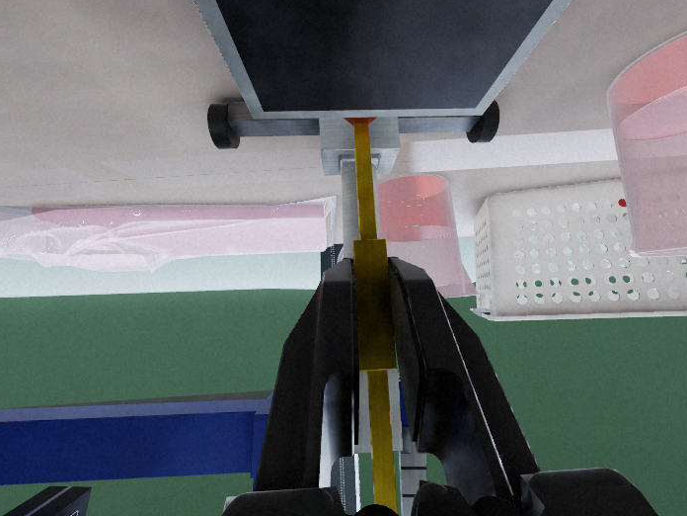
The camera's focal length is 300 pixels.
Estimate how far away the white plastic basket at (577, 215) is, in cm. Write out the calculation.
Physical size ≈ 14.5 cm
Edges: (600, 181), (604, 318)
Size in pixels = √((604 − 600)² + (318 − 181)²) = 137 px
Distance = focal length × physical size / size in pixels = 300 × 14.5 / 137 = 31.8 cm
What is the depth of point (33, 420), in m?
0.098
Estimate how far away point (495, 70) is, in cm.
7.6
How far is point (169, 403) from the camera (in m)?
0.111
